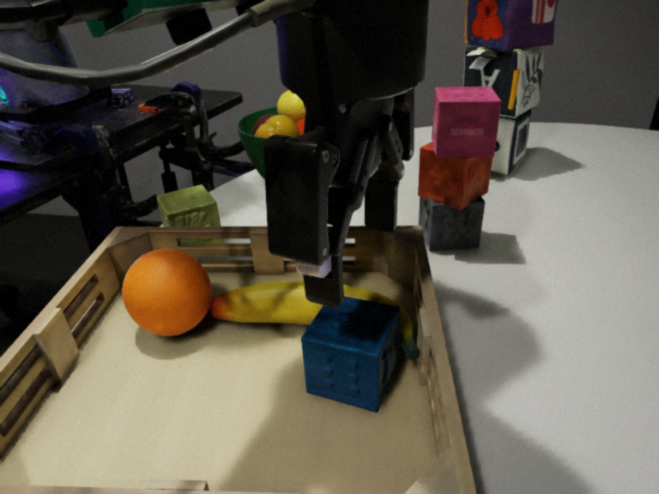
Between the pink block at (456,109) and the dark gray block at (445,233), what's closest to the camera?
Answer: pink block
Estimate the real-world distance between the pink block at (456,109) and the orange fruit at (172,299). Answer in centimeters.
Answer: 29.3
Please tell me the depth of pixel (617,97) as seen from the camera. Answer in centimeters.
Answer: 156.1
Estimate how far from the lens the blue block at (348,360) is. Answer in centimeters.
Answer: 32.5
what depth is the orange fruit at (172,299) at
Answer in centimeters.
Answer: 37.9
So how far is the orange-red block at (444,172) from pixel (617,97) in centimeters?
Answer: 140.4
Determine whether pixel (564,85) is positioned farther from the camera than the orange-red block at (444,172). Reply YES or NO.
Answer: YES.
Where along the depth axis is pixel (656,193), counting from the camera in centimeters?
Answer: 61.6
